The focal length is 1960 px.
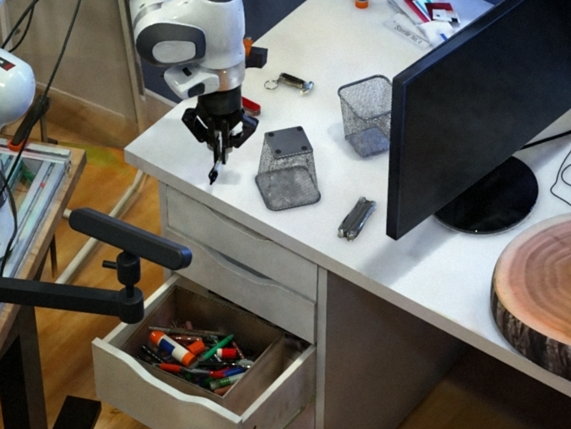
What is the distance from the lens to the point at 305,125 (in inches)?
137.17

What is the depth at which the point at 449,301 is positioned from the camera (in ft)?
10.40

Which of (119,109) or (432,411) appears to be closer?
(432,411)

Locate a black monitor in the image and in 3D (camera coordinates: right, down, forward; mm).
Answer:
[470, 149], at (298, -104, 3157)

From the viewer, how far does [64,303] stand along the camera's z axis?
2.63 meters

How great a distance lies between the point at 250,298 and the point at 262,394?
18.9 cm

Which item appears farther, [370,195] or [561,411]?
[561,411]

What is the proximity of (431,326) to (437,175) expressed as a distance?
0.79 m

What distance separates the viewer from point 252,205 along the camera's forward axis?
131.09 inches

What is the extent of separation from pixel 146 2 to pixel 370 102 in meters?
0.50

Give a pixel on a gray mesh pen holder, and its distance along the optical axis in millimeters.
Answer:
(374, 143), 3448 millimeters

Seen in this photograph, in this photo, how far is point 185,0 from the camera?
3.10 metres

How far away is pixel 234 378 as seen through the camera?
11.377ft

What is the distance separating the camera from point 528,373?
3096 millimetres

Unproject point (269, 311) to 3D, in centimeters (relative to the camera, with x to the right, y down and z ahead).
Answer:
(-2.8, 17.3, 346.7)

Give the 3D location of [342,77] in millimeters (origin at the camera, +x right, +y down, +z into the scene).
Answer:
(105, -251, 3584)

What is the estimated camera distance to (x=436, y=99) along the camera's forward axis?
2.99 meters

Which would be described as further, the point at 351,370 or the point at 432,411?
the point at 432,411

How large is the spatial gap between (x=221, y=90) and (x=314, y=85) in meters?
0.41
